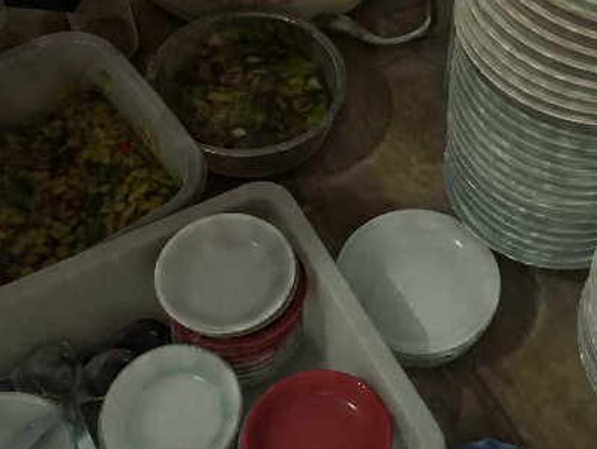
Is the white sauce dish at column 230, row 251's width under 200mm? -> yep
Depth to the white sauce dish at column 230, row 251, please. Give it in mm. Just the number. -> 631
